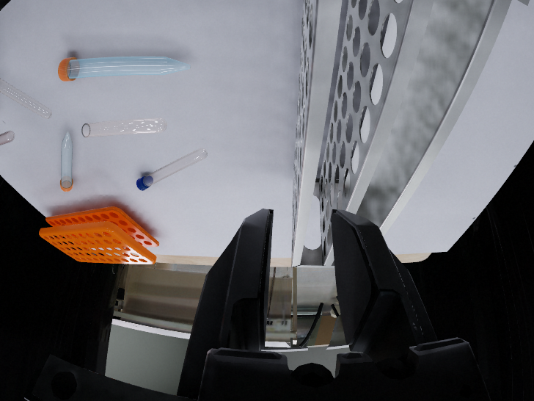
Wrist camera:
Input: The orange plastic tube rack near (118, 225) closer than 70 cm to the fingertips?
Output: Yes
Input: Should the jaws be shifted right to match up with the silver metal tube rack near (425, 87)?
Output: Yes
Input: What about the orange capped translucent tube near (65, 162), within 20 cm of the jaw tips?
Output: No
Input: How far do the fingertips need to slide left or right to match up with the open clear tube near (95, 130)? No need to be exact.
Output: Maybe 20 cm left.
Input: Horizontal alignment with the spot at (277, 2) requires moving which way, left or right?
Output: Left!
Input: Is the open clear tube near (95, 130) still farther away than 30 cm along the line the tool tip is pointing?
Output: No
